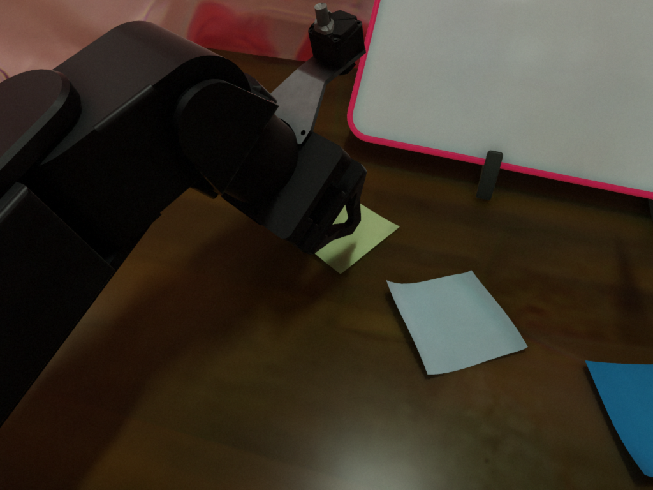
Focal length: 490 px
depth from camera for point (337, 168)
Give it in mm. Leave out the unit. 292
So how far away from us is the dark grey whiteboard stand at (483, 193) in this picture (mm)? Leave out the unit. 441
Point (79, 152) vs the light blue sticky note at (435, 310), which is nearer the lens? point (79, 152)
Which is nearer to us in this shot, point (557, 95) or point (98, 228)? point (98, 228)
Find the depth of point (543, 51). Give it in mm. Leave out the unit. 438
Need depth of point (612, 422) from the camera. Give it in mm. Leave out the unit. 293
what is distance of point (493, 10) to the camera
Give it in mm. Leave out the unit. 448
